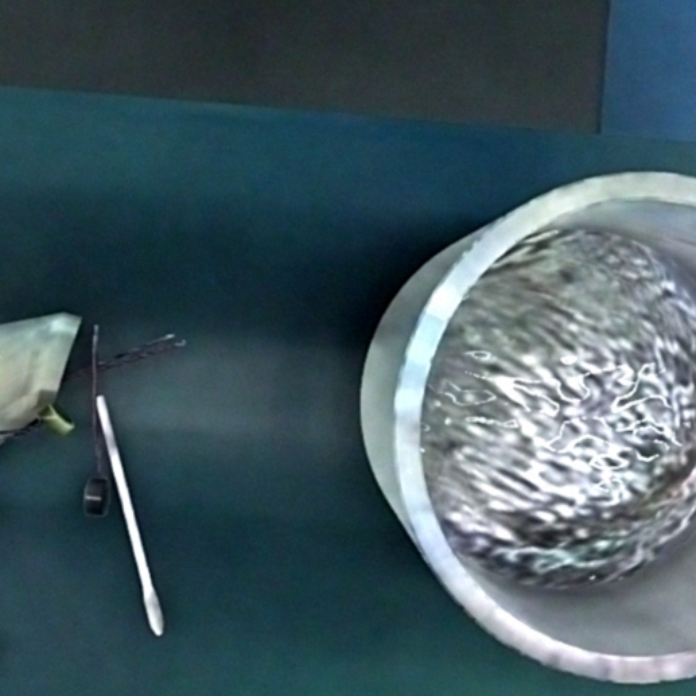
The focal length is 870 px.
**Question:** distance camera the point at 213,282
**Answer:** 0.219 metres

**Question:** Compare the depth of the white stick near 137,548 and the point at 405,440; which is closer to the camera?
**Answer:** the point at 405,440

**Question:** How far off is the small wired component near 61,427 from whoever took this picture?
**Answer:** 0.208 metres

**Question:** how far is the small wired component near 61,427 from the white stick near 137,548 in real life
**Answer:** 0.036 metres

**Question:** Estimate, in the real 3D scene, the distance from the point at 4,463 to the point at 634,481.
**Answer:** 0.150 metres

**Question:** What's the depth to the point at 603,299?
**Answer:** 0.181 metres

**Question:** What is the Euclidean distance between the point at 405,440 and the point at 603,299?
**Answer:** 0.057 metres

